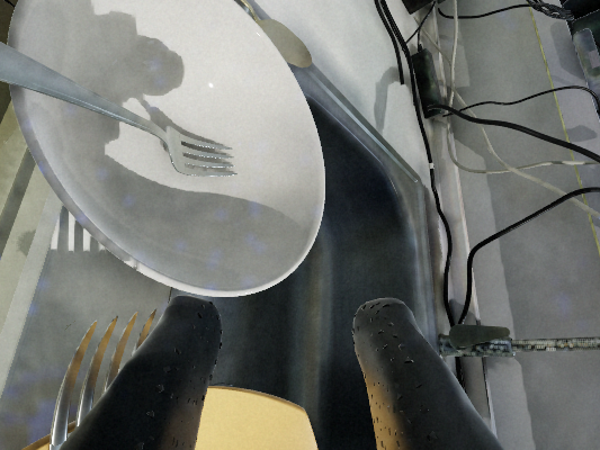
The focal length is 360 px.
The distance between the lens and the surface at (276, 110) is 24.4 centimeters.
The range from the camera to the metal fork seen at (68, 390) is 10.3 centimeters.
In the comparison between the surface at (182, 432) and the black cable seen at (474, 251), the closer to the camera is the surface at (182, 432).
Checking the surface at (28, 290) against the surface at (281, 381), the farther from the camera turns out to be the surface at (281, 381).
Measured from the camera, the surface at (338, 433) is 51.9 centimeters away.
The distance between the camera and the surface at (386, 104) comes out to 57.4 centimeters.
